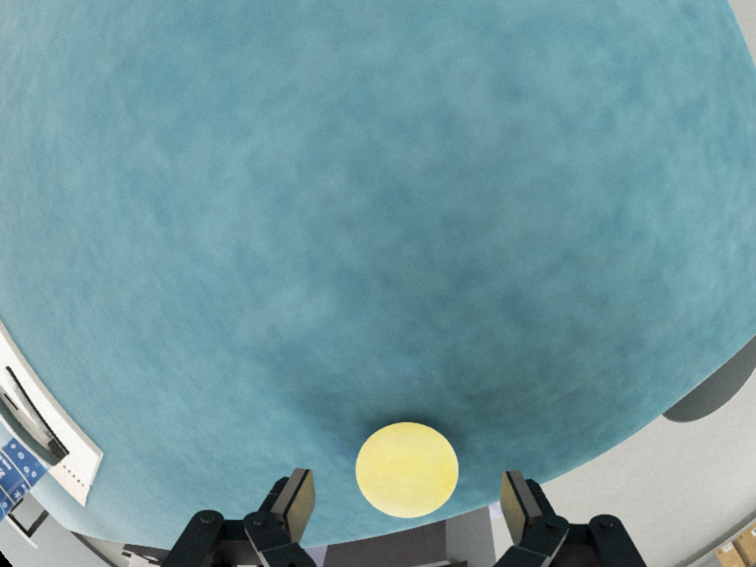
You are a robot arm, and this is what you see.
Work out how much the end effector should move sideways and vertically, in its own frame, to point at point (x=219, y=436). 125 mm left, then 16 mm down
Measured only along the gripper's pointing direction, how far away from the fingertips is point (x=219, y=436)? 51 mm
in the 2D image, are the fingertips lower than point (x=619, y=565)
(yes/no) No
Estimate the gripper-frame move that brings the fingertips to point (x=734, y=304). 195 mm right, then 73 mm up, then 11 mm forward
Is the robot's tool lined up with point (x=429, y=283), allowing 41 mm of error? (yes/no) No
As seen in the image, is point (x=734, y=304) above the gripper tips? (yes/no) Yes
